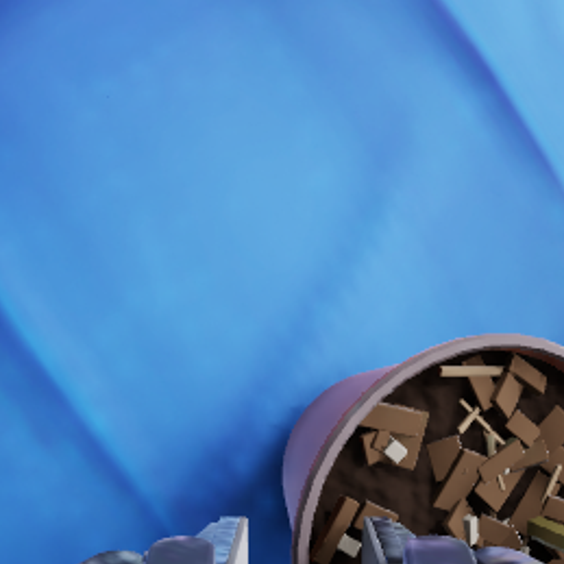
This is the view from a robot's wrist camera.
Prompt: From this vantage point, how far off is point (184, 99), in millimeters? Answer in a sentence.
Response: That's 254 mm.

Prompt: How far from the camera would you say point (319, 170) is, in millimeters? Answer in a sentence.
Response: I'd estimate 262 mm.

Prompt: Range to point (136, 125), in millimeters? Tell me briefly.
Response: Approximately 250 mm.

Prompt: How far is point (319, 170) away from point (305, 64), in millimeters? Answer in a sentence.
Response: I get 47 mm.

Prompt: Which one is more in the foreground, point (305, 64) or point (499, 477)? Answer in a sentence.
Response: I'd say point (499, 477).

